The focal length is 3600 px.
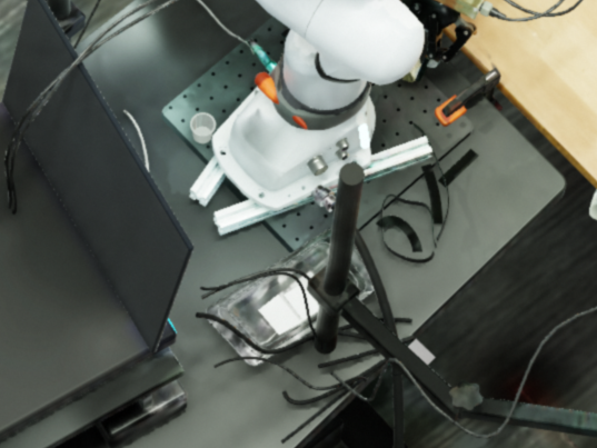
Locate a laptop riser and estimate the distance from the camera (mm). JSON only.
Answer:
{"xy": [147, 370], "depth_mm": 4591}

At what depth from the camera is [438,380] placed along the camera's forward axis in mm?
4494

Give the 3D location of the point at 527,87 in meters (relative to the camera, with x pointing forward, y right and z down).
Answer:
(4.889, 0.311, -0.185)

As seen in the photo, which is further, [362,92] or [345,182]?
[362,92]

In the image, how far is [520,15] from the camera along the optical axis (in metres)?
4.931

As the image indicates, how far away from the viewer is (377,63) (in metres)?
4.442

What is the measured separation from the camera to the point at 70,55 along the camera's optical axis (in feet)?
14.551

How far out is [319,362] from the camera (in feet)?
15.495

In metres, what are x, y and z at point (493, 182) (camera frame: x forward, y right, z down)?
(4.833, 0.261, -0.055)

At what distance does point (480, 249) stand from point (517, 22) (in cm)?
34.0

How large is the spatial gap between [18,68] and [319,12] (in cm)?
41.7

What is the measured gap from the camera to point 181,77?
191.97 inches

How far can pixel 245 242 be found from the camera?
478.5 cm

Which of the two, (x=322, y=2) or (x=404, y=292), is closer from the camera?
(x=322, y=2)

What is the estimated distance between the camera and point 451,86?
4.887 metres

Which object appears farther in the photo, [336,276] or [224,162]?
[224,162]

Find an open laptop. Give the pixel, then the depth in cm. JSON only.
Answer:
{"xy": [81, 176], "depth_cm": 455.2}

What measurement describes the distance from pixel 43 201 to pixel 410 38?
0.547 meters

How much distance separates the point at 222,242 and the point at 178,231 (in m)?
0.437
